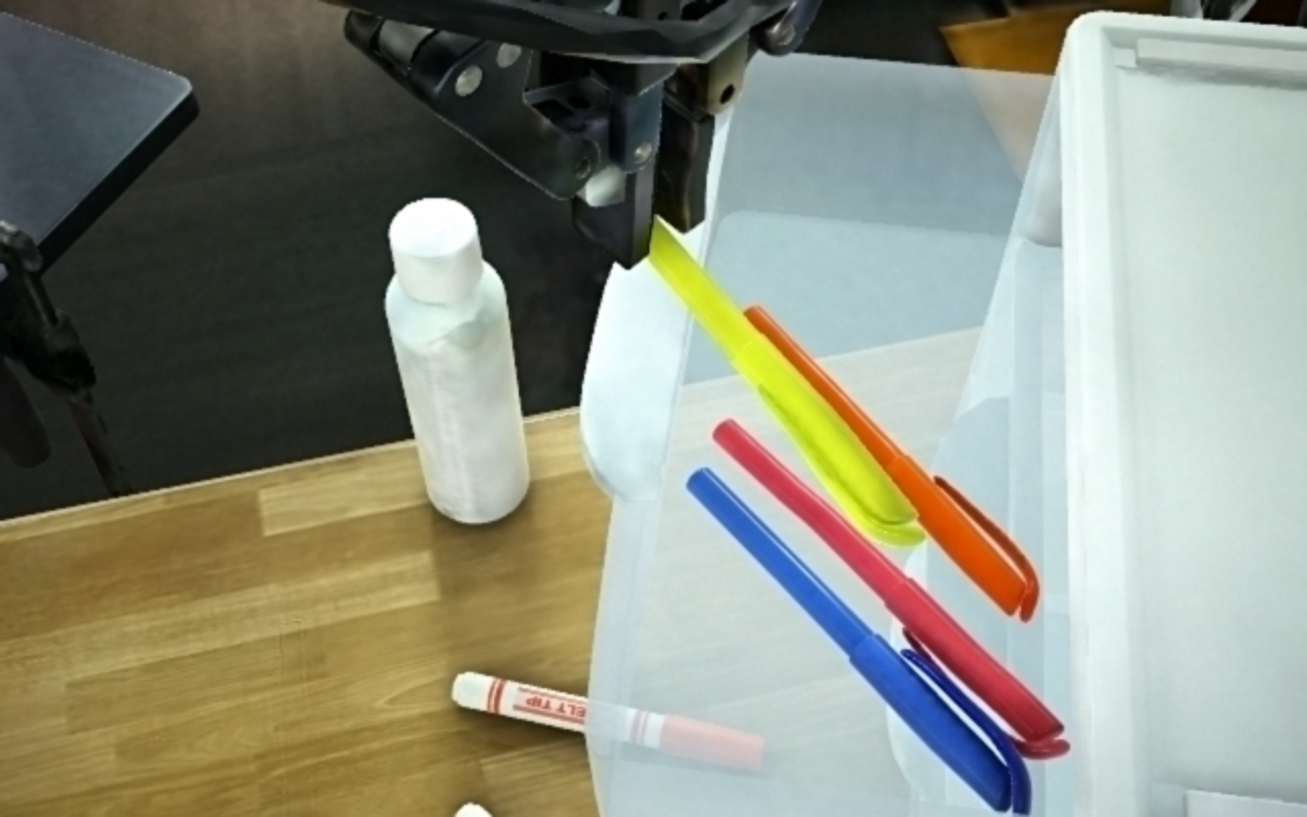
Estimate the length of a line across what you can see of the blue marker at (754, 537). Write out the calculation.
Actual span: about 7.2 cm
Edges: (692, 475), (859, 643)
Apparent span = sqrt((859 - 692)^2 + (643 - 475)^2) = 237 px
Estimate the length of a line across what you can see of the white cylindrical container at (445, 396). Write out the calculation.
Actual span: about 4.8 cm
Edges: (406, 403), (516, 386)
Apparent span = sqrt((516 - 406)^2 + (403 - 386)^2) = 111 px
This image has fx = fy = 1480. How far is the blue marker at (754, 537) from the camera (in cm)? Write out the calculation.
Distance from the camera = focal length * actual span / apparent span = 1480 * 7.2 / 237 = 45.0 cm
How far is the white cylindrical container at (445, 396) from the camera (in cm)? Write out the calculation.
Distance from the camera = focal length * actual span / apparent span = 1480 * 4.8 / 111 = 64.0 cm
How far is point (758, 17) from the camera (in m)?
0.20
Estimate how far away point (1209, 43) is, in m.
0.45
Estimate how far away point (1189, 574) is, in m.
0.34
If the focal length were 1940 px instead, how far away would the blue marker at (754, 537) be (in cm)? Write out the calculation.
Distance from the camera = focal length * actual span / apparent span = 1940 * 7.2 / 237 = 58.9 cm
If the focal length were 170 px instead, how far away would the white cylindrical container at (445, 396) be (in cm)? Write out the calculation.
Distance from the camera = focal length * actual span / apparent span = 170 * 4.8 / 111 = 7.4 cm
